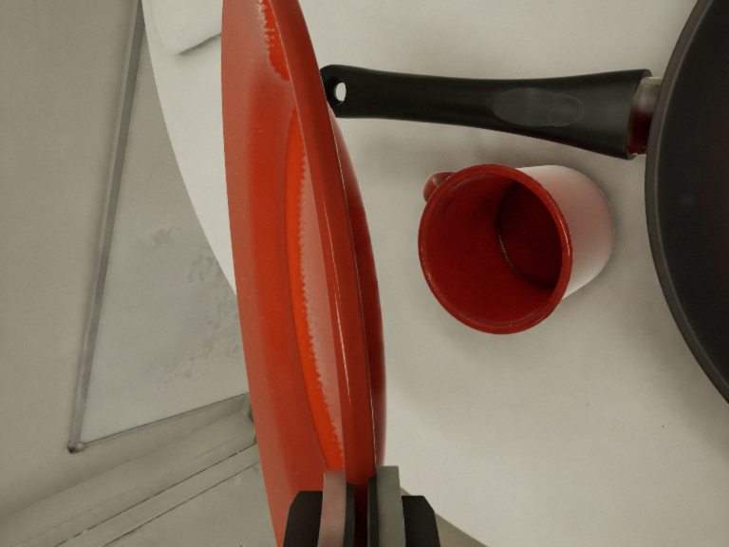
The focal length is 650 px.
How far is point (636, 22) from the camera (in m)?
0.351
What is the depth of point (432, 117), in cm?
35.1
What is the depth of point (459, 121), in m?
0.344
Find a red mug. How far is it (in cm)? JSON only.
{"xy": [553, 228], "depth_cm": 40.1}
